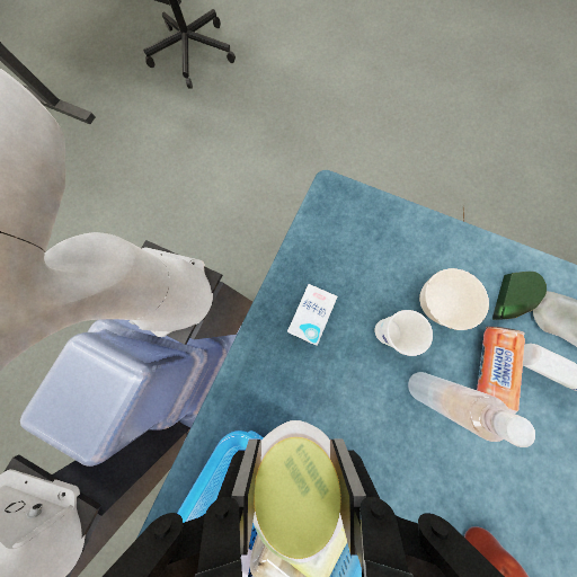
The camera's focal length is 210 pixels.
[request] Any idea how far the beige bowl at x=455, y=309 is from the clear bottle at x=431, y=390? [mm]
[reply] 192
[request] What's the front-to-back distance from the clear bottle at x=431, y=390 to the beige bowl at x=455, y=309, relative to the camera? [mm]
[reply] 85
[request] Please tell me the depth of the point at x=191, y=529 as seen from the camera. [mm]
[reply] 74
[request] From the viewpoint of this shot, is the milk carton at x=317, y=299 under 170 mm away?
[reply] no
